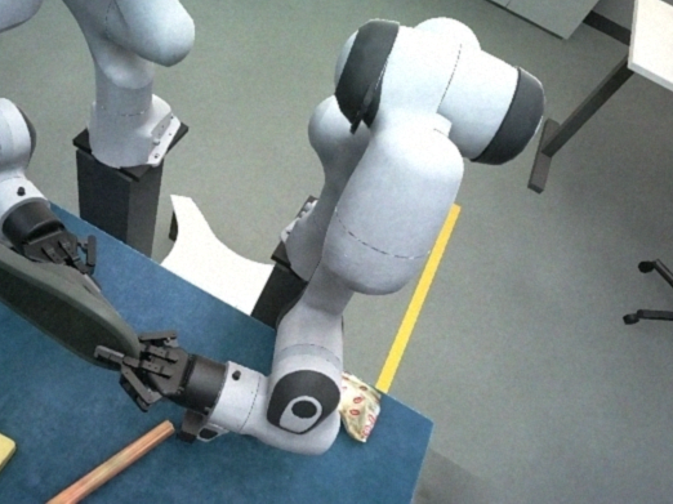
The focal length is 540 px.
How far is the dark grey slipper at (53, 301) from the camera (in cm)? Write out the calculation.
True span: about 10.1 cm
Edges: (35, 327), (76, 269)
Span in pixels = sqrt((76 - 35)^2 + (327 - 269)^2) = 71 px
Depth = focal length * true span / span in pixels = 540 * 10.1 / 71 = 76.8 cm
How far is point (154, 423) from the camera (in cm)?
90.4
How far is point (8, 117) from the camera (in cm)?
76.6
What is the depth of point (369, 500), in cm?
92.1
